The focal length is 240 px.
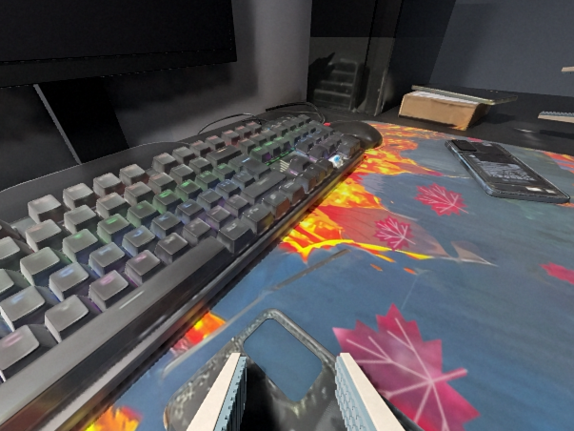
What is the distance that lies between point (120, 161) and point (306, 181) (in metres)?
0.239

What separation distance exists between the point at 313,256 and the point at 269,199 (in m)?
0.057

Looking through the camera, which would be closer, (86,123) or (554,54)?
(86,123)

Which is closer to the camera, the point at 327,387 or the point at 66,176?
the point at 327,387

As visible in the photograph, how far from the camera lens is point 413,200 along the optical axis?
0.813 feet

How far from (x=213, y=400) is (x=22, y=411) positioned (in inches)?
2.92

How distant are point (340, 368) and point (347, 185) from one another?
0.662 feet

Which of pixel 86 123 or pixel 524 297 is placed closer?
pixel 524 297

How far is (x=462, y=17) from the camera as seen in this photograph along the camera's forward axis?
1312mm

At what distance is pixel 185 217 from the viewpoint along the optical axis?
0.554 feet

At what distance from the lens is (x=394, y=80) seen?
505mm

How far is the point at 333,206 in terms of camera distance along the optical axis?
23.8 cm

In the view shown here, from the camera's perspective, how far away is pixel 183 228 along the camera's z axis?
0.159 meters

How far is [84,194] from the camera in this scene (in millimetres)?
161

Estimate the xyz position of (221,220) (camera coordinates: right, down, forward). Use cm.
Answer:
(-4.7, 0.4, 16.8)

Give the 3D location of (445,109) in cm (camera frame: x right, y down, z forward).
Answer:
(29.0, -19.3, 44.4)

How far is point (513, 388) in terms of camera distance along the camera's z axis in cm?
11.5
